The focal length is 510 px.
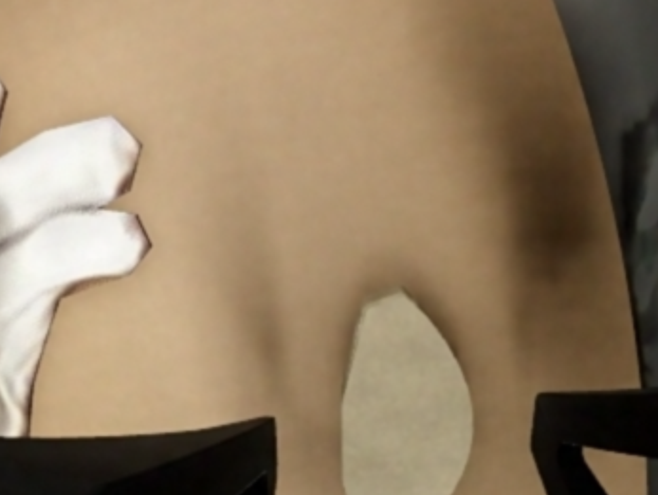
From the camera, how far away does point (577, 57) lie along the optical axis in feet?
0.39

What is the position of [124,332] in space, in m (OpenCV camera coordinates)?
(-0.053, 0.024, 0.126)

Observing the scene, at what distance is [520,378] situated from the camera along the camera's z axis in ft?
0.41

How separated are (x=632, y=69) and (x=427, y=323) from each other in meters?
0.09

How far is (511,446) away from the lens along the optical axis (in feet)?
0.42

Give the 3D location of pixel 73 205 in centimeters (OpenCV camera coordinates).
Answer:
(-6.5, -0.8, 11.9)

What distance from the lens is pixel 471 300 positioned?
12.2 centimetres

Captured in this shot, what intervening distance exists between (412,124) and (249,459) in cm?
8.1

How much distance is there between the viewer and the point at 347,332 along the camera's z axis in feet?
0.41

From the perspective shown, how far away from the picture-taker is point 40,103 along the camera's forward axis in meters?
0.12

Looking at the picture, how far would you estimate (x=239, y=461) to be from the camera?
7.1 cm

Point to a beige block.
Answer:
[410,404]

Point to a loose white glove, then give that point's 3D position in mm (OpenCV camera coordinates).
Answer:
(6, 219), at (-86, -4, 119)

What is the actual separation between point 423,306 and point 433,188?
2.8 centimetres

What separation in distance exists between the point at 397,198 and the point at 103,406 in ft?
0.32

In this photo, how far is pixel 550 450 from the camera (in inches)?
3.67
